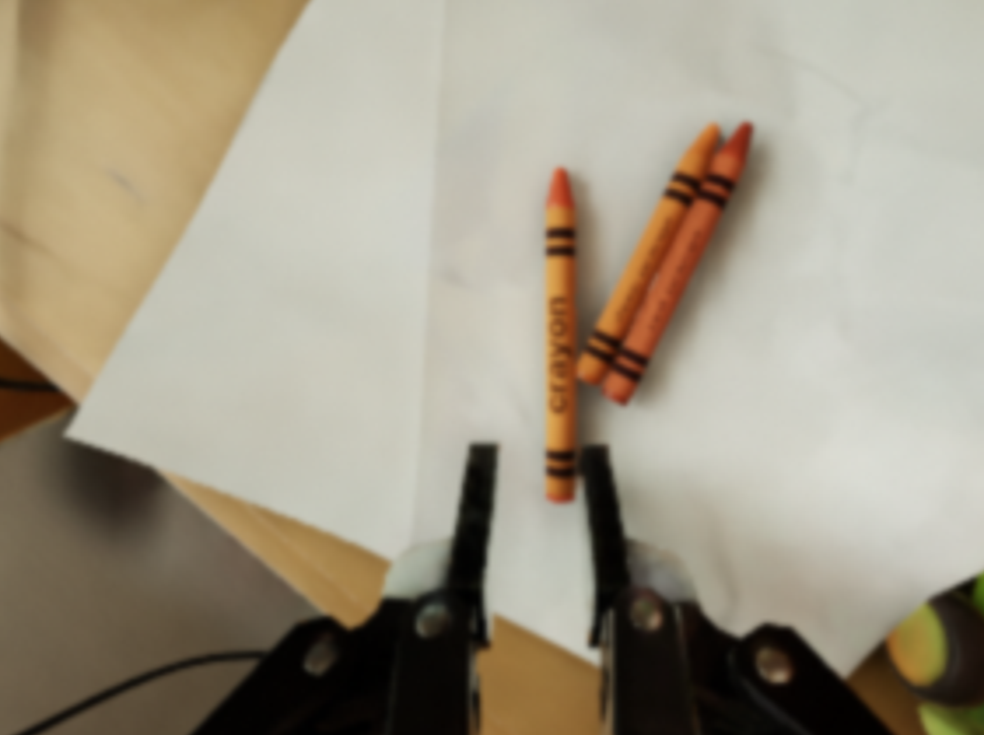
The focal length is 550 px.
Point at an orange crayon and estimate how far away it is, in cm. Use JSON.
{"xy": [565, 351], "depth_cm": 14.4}
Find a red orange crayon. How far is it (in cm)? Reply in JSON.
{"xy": [670, 285], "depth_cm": 14.2}
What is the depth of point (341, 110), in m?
0.138
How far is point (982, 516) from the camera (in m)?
0.126
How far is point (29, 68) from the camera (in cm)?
15.5
